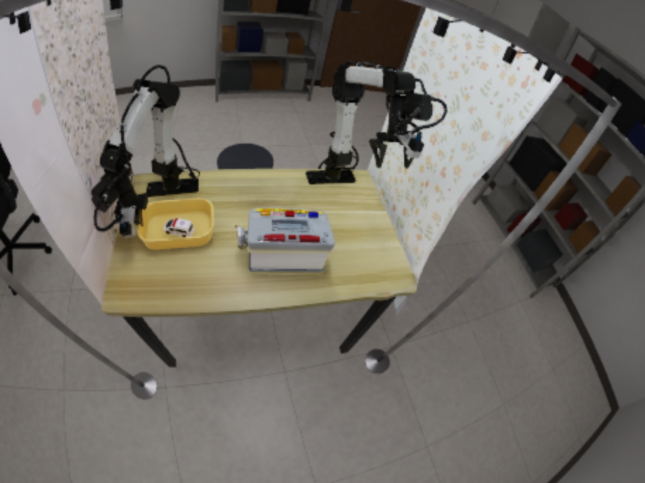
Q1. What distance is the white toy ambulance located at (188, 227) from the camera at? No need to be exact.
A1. 88cm.

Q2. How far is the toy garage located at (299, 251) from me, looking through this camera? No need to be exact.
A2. 82cm.

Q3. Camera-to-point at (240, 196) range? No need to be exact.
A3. 107cm.

